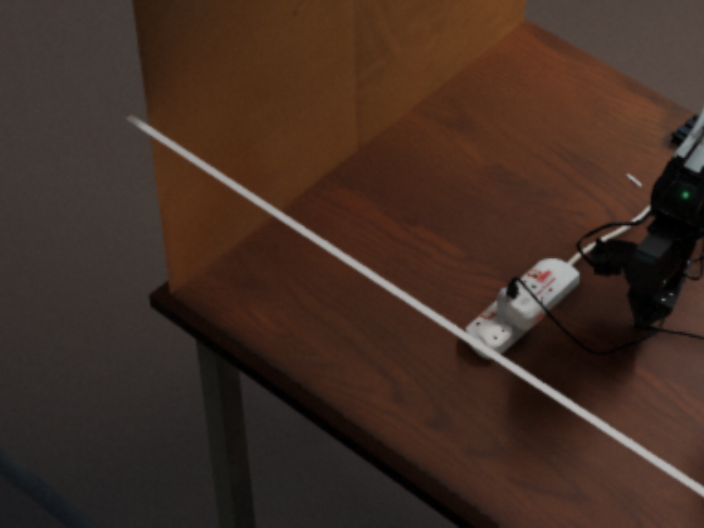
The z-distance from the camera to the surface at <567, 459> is 3.2 m.
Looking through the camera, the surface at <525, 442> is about 3.2 m away.
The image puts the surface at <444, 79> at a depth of 3.7 m.
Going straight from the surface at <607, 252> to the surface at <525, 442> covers 0.3 m.
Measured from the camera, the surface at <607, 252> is 3.2 m away.
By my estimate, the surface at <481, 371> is 3.3 m from the camera.
